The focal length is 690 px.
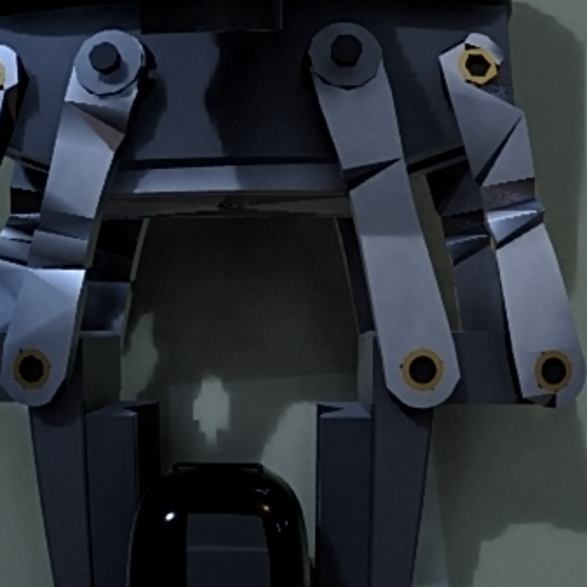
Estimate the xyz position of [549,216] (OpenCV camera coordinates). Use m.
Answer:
(0.063, -0.020, 0.164)

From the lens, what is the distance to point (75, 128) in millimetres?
98

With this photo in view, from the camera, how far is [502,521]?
134mm

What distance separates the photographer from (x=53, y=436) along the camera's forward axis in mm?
100

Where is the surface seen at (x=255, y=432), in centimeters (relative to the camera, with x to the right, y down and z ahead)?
(-0.8, 2.9, 14.2)

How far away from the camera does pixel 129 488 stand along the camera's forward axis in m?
0.101

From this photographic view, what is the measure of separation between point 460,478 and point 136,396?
71 mm

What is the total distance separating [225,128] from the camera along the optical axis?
102mm

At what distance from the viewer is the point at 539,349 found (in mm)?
96

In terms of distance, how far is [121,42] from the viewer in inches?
3.83

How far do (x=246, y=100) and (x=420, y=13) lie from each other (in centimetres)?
3.1

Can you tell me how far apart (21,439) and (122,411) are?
0.049 m

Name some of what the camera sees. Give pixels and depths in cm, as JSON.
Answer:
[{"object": "black stapler", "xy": [239, 558], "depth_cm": 8.4}]

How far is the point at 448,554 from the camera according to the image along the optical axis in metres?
0.131
